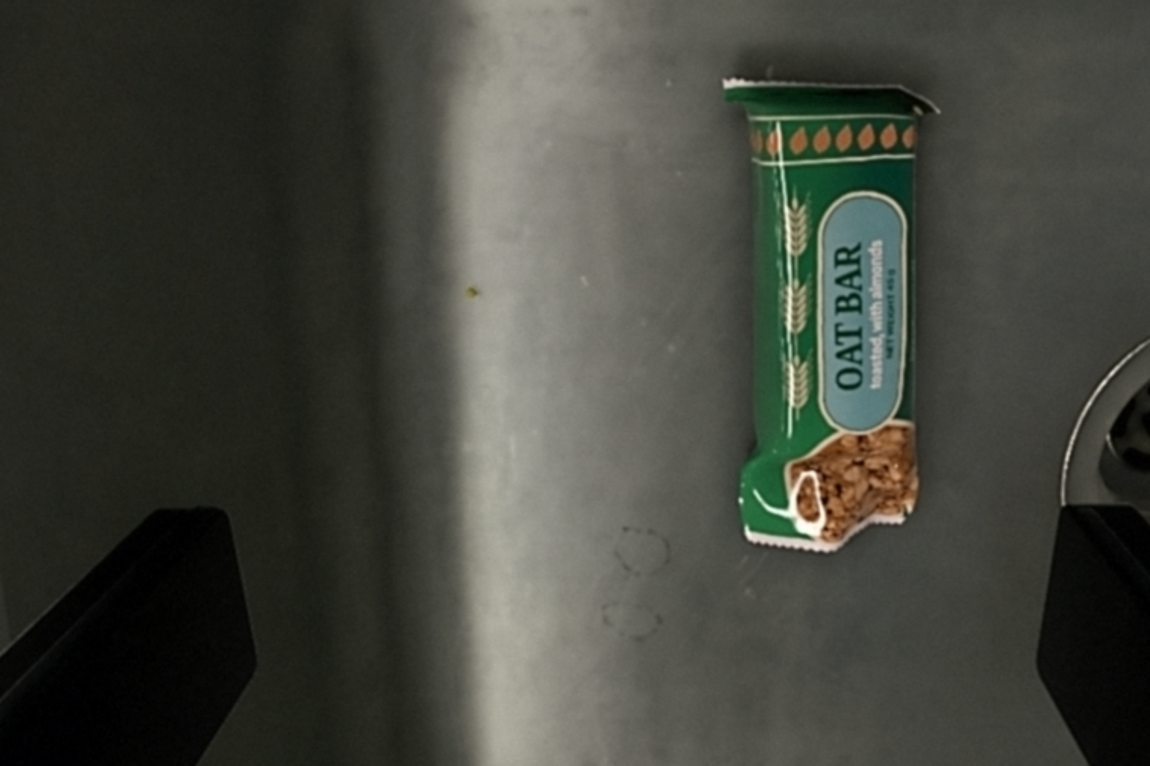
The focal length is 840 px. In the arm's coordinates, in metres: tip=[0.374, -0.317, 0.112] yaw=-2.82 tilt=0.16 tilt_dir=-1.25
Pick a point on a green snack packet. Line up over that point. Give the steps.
Green snack packet: pixel (843, 483)
Going straight down, the gripper lands at: (666, 304)
Error right in the image ~ 0.051 m
Error up in the image ~ -0.050 m
Image right, in the arm's axes = (cos(yaw), sin(yaw)) = (cos(-2.82), sin(-2.82)) = (-0.949, -0.316)
Image up, in the arm's axes = (-sin(yaw), cos(yaw)) = (0.316, -0.949)
Move = error right * image right + error up * image up = 0.051 * (-0.949, -0.316) + (-0.050) * (0.316, -0.949) = (-0.064, 0.031) m
Goal = tip + move = (0.374, -0.317) + (-0.064, 0.031) = (0.310, -0.286) m
Length of the move = sqrt((-0.064)**2 + 0.031**2) = 0.071 m
Already lined up (within 0.02 m)? 0.071 >= 0.02, so no
